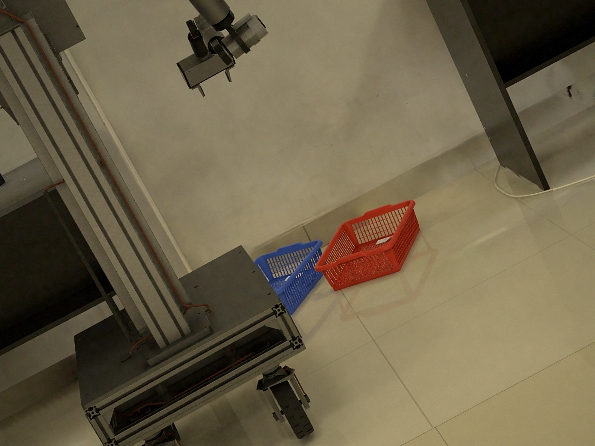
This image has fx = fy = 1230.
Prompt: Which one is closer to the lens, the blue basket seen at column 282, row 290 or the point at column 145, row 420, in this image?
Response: The point at column 145, row 420.

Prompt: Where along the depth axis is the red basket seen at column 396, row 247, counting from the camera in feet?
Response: 12.0 ft.

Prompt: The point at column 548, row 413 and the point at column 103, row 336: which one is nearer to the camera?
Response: The point at column 548, row 413.

